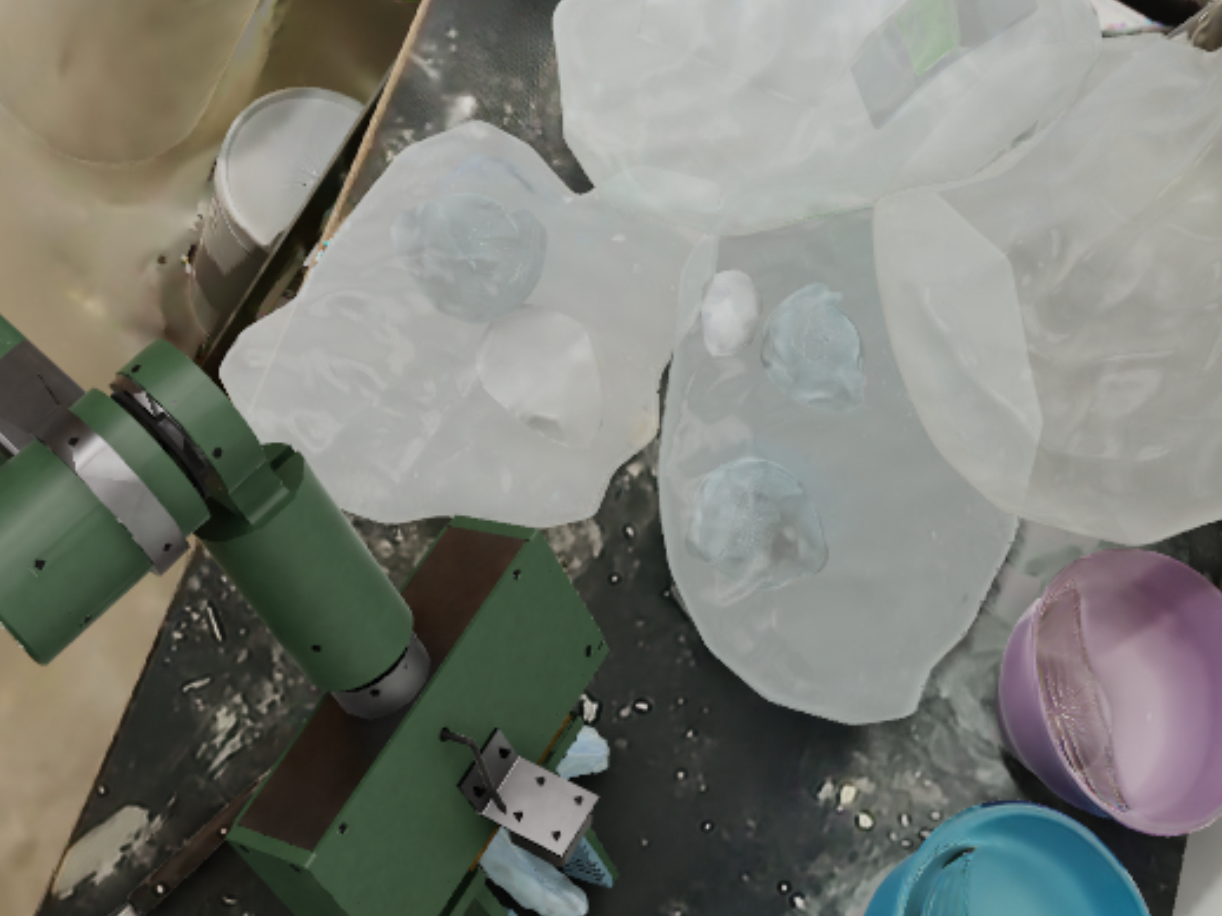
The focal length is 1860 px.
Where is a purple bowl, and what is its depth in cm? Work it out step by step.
Location: (1157, 712)
Opposite edges: (1092, 814), (1176, 560)
Size in pixels = sqrt((1176 - 1092)**2 + (814 - 560)**2) = 268 px
Real size ~ 12.6 cm
Depth = focal length * real size / size in pixels = 1860 * 12.6 / 268 = 87.4 cm
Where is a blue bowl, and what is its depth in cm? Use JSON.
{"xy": [1032, 914], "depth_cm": 83.1}
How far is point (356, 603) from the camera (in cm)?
61.6
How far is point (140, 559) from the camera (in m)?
0.56
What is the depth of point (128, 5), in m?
1.55
